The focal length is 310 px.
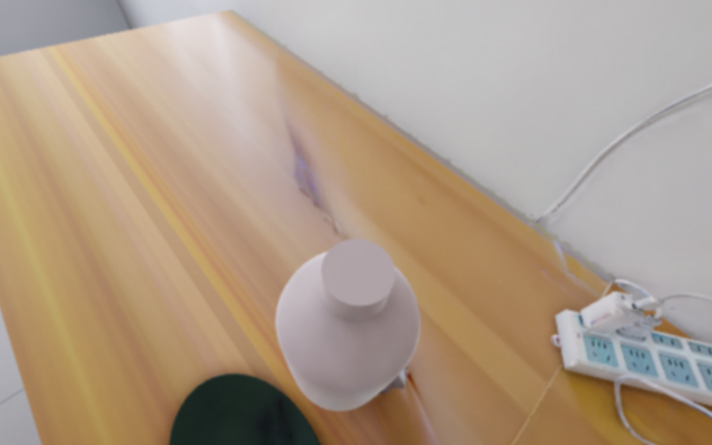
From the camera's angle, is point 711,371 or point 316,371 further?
point 711,371

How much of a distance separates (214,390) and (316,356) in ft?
0.695

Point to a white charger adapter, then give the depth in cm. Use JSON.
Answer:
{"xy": [610, 311], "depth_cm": 33.0}

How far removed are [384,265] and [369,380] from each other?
0.061 m

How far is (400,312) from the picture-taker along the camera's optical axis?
16.6 centimetres

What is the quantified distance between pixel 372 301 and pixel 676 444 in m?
0.429

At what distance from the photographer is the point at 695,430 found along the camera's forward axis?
1.098 ft

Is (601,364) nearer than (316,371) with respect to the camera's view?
No

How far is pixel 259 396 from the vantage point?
0.303 meters

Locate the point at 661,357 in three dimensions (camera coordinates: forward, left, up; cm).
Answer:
(35.0, -34.2, -15.4)

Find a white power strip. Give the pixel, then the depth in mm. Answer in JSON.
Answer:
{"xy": [711, 383], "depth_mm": 338}

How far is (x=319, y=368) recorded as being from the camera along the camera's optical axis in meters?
0.155

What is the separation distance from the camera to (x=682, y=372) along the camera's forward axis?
0.342 metres

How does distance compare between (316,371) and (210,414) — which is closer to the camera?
(316,371)

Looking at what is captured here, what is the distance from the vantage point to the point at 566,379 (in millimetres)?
354

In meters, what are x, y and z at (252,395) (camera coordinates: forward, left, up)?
(0.303, 0.102, -0.171)

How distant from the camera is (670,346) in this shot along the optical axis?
0.360 metres

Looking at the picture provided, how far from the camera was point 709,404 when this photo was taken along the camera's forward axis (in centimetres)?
34.8
